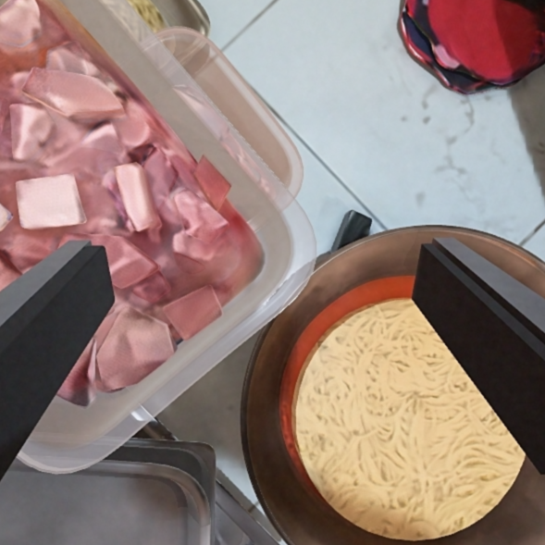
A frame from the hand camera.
[INFO] true distance the point at (414, 42) to the pork chunk at (197, 223) (cm): 35.0
[INFO] depth of the point at (98, 293) (cm): 7.5
[INFO] farther item, the pork chunk at (197, 223) vs the point at (405, 240): point at (405, 240)
[INFO] depth reading for the point at (181, 204) (cm): 34.1
[INFO] range to the point at (394, 252) (cm): 42.3
[INFO] closest between the point at (15, 451) and the point at (422, 379): point at (15, 451)
